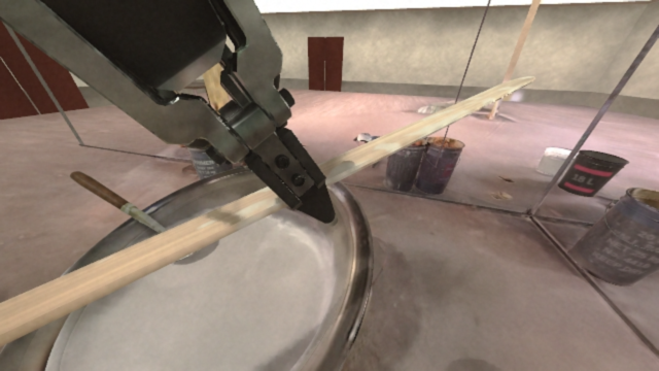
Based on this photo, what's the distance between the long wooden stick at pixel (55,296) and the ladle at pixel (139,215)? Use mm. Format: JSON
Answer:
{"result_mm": 472}
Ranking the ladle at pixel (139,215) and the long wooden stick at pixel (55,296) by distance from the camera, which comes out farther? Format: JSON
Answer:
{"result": "ladle"}
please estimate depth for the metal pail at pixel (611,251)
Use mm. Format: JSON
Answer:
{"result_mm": 1054}
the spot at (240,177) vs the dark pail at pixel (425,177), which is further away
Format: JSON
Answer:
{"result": "dark pail at pixel (425,177)"}
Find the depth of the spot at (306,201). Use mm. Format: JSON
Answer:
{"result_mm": 93}
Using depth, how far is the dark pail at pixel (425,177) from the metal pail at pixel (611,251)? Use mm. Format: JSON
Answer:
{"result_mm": 1055}
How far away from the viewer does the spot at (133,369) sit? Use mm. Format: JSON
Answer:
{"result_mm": 272}
